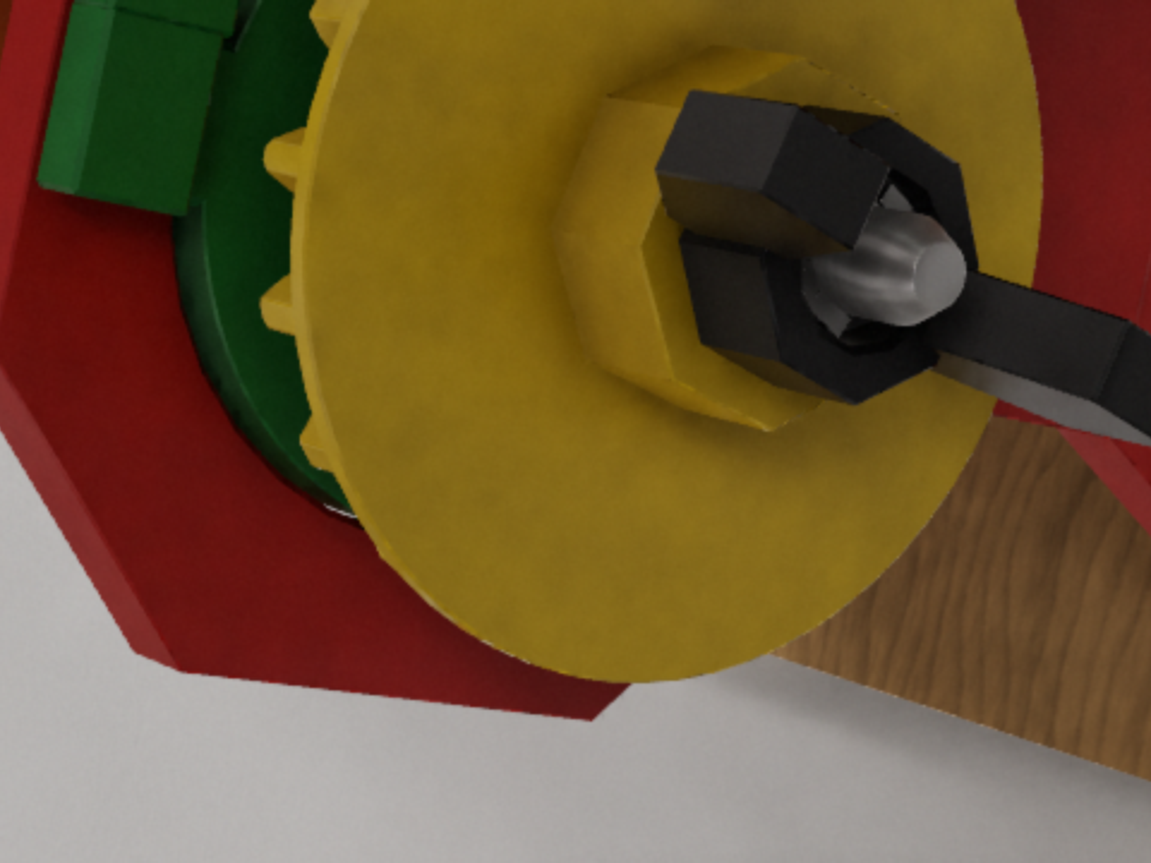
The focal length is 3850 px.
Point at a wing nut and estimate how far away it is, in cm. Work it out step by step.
Location: (758, 231)
Edge pixels: (905, 380), (938, 151)
Size in the image = sqrt((938 - 905)**2 + (380 - 151)**2) = 231 px
Real size ~ 2.1 cm
Distance = focal length * real size / size in the image = 3850 * 2.1 / 231 = 35.0 cm
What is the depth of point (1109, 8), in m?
0.434
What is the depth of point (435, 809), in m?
0.654
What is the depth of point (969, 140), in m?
0.381
